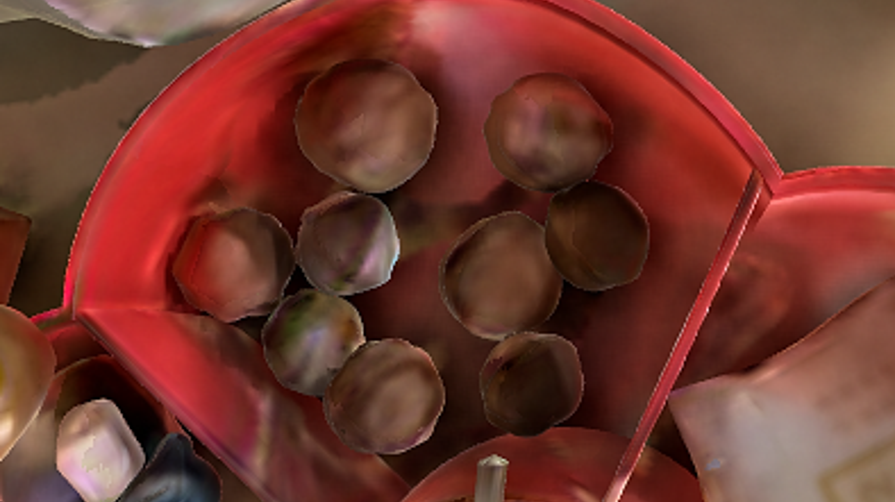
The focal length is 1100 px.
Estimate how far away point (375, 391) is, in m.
0.231
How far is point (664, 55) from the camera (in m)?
0.196
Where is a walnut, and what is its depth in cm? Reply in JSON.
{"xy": [332, 262], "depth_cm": 23.4}
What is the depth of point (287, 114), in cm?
24.2
